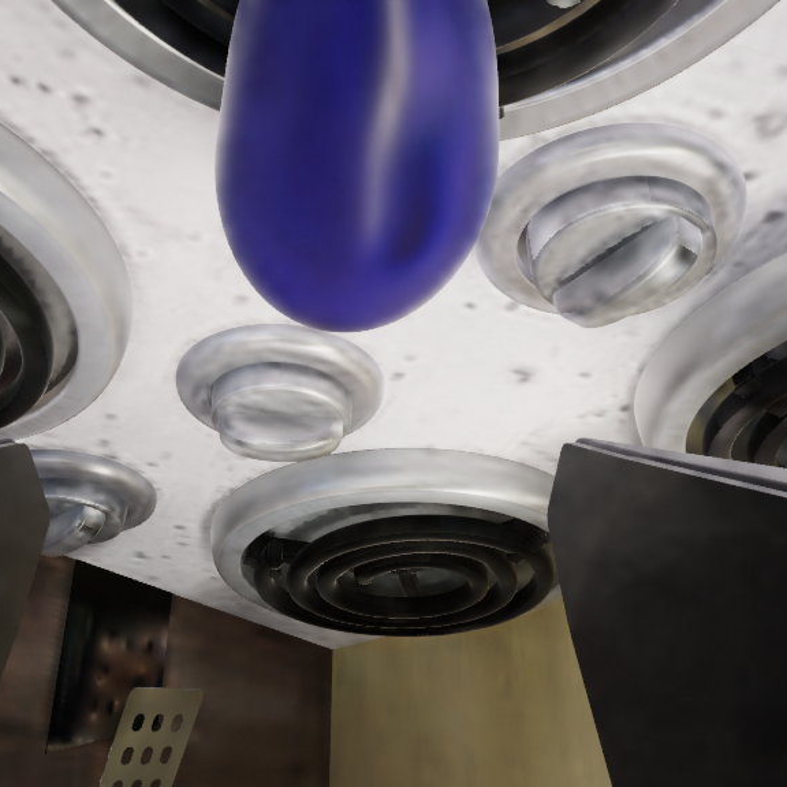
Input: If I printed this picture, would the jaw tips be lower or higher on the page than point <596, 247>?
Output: Lower
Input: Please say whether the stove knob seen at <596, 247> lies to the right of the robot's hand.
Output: Yes
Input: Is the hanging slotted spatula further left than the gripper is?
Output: Yes
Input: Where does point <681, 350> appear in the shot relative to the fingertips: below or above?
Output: Above
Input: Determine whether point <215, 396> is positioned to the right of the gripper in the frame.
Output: No
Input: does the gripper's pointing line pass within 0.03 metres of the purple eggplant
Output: Yes
